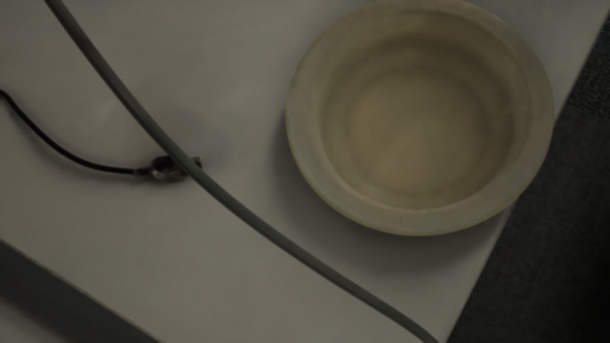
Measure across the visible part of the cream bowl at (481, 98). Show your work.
Physical size ≈ 15.8 cm
Edge pixels: (285, 117), (554, 117)
Apparent size = 554 - 285 = 269 px
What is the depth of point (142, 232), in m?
0.44
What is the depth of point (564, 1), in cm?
45.1
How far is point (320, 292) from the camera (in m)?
0.41
